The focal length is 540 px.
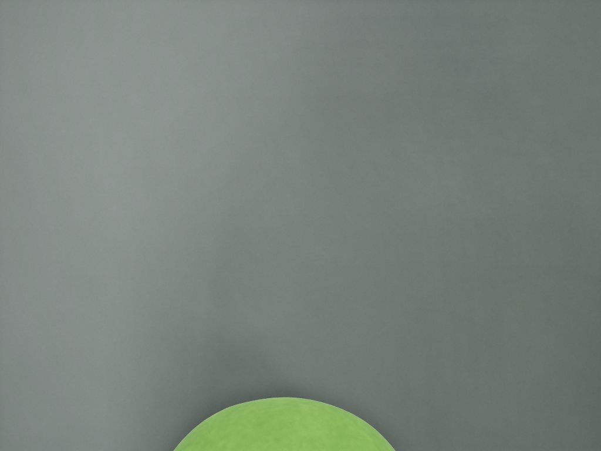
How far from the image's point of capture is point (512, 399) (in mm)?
177

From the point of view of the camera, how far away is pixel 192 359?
0.579 feet

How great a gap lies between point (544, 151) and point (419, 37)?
0.206 ft

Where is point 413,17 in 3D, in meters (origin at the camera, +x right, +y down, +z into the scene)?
(0.043, -0.079, 0.203)

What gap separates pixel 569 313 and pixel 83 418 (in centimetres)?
16.5

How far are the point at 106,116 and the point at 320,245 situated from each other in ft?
0.295

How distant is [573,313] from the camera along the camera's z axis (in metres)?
0.183

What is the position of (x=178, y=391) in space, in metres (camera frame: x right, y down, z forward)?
(-0.040, 0.054, 0.174)

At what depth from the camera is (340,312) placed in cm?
18.1

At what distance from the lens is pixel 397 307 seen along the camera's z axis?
7.15 inches

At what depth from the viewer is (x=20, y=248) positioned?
0.182m

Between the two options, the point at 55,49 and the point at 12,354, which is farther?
the point at 55,49

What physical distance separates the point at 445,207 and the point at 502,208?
20mm

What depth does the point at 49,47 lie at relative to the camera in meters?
0.197

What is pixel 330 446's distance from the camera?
12.3 cm

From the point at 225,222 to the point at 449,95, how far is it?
0.310ft

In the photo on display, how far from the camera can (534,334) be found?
18.1 centimetres

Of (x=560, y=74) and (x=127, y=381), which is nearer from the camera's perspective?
(x=127, y=381)

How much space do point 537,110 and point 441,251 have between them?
0.214 ft

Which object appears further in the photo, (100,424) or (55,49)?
(55,49)

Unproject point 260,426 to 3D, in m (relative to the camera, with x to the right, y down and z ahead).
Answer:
(-0.009, 0.048, 0.127)
